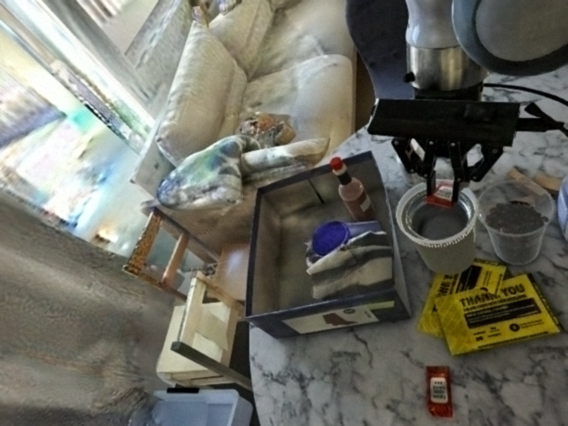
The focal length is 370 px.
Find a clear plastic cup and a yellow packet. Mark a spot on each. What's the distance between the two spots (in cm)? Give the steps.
Clear plastic cup: at (501, 223), depth ≈ 54.0 cm
Yellow packet: at (493, 276), depth ≈ 61.6 cm
Offset in the image plane ≈ 9.4 cm
Depth offset = 61.6 - 54.0 = 7.6 cm
Total distance = √(offset in the image plane² + depth offset²) = √(9.4² + 7.6²) = 12.1 cm
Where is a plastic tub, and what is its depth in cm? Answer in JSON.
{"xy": [453, 259], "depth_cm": 58.9}
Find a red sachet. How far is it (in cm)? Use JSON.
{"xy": [439, 193], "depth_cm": 53.9}
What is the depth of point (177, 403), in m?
1.52
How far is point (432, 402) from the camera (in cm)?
55.5
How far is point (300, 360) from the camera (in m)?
0.69
